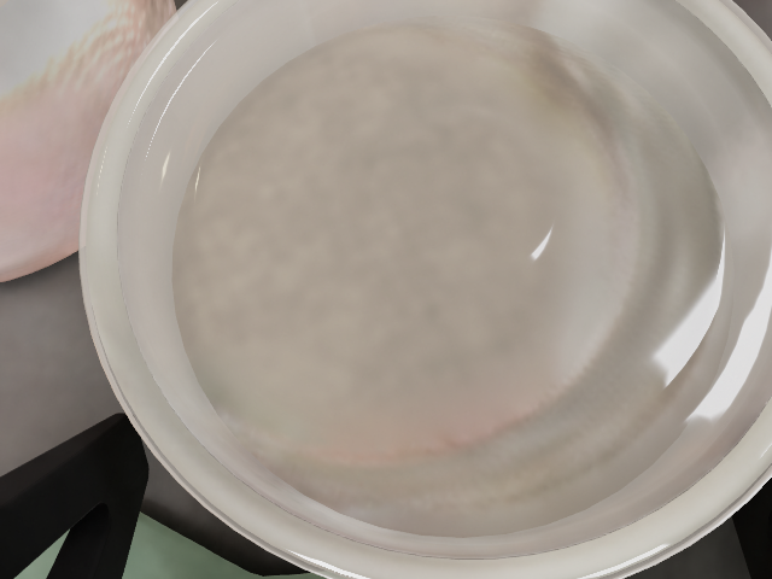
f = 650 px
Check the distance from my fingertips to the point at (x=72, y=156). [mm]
93mm.

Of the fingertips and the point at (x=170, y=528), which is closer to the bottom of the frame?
The point at (x=170, y=528).

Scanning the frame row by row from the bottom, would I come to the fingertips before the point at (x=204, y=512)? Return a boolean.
False.

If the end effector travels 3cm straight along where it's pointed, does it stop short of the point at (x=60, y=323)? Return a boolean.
True

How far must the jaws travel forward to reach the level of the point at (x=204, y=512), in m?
0.016m.

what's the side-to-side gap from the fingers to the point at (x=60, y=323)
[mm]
88mm to the left.

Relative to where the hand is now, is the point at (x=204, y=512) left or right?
Left.

